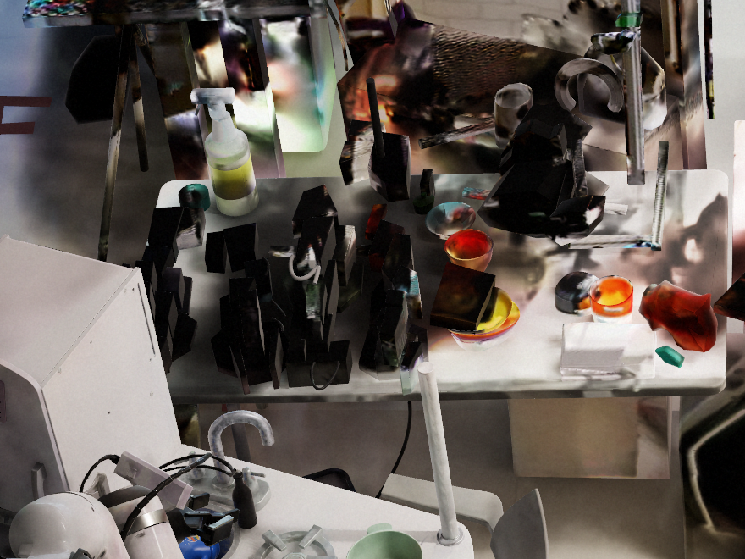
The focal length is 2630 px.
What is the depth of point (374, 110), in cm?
503.9
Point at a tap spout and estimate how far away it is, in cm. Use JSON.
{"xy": [236, 414], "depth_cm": 411.9}
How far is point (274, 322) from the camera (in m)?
4.902
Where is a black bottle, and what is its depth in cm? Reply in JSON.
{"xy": [243, 502], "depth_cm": 411.7}
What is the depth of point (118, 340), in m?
4.056
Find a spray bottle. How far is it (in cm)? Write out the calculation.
Location: (227, 174)
Edges: (206, 155), (248, 144)
Size in pixels = sqrt((248 - 206)^2 + (155 - 144)^2) = 43 px
Physical size ≈ 8.4 cm
Distance = focal length * physical size / size in pixels = 2630 * 8.4 / 43 = 513.8 cm
